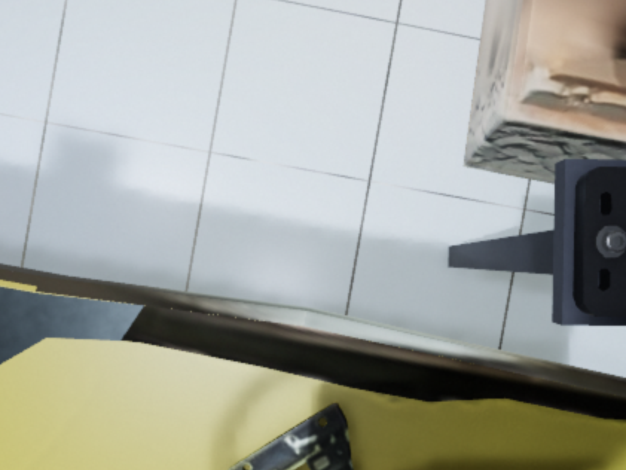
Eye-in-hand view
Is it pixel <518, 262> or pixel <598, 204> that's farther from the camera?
Pixel <518, 262>.
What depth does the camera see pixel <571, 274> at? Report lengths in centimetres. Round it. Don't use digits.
Twenty-two centimetres.
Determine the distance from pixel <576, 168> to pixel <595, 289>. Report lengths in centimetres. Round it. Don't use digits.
Six centimetres.
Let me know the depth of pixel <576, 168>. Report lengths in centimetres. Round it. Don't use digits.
Twenty-two centimetres.
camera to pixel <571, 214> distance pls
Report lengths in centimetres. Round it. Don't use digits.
Twenty-two centimetres.
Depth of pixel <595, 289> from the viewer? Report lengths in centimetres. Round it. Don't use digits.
Twenty-one centimetres.
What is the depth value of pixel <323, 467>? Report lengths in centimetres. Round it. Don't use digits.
Twenty-three centimetres.
